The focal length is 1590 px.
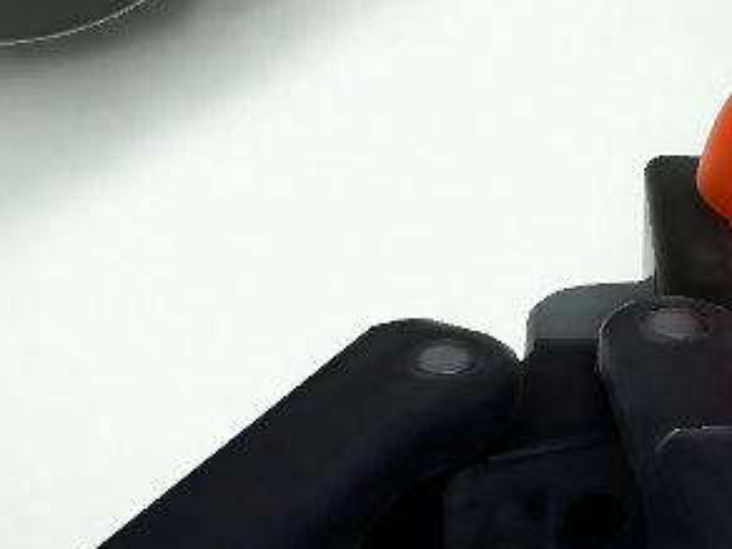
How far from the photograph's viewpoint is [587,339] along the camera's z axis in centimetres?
13.3

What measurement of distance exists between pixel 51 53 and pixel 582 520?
0.763ft

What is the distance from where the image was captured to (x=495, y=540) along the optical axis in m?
0.12

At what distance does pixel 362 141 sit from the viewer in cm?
32.4

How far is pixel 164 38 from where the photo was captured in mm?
331

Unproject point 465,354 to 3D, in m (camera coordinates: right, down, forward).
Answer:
(0.007, 0.006, 0.119)

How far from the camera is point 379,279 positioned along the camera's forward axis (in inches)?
12.45

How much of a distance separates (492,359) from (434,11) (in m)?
0.22

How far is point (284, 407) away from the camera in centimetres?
11.4

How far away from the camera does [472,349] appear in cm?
12.0

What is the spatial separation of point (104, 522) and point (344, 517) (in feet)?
0.68

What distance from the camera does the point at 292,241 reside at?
31.9cm

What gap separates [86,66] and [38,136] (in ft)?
0.06

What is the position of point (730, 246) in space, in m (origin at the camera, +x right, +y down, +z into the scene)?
(0.033, -0.002, 0.142)

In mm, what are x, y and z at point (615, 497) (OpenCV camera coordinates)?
(19, 17, 122)

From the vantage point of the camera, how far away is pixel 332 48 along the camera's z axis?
33.0 centimetres

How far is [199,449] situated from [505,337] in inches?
2.48
